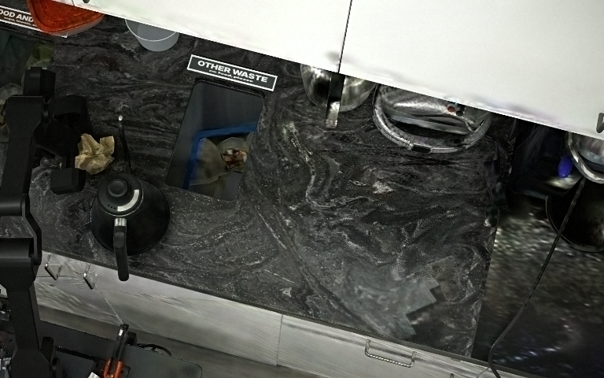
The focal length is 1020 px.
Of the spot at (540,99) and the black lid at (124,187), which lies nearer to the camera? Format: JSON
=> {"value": "spot at (540,99)"}
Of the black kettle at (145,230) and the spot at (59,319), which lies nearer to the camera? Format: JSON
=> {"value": "black kettle at (145,230)"}
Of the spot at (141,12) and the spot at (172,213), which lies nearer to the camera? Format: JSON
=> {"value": "spot at (141,12)"}
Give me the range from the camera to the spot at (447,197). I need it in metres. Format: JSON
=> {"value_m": 2.01}
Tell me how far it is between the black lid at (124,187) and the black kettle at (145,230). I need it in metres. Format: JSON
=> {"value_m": 0.13}
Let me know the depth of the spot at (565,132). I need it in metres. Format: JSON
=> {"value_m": 1.77}
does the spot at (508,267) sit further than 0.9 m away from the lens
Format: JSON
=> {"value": true}
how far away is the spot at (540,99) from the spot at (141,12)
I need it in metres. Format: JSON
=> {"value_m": 0.61}
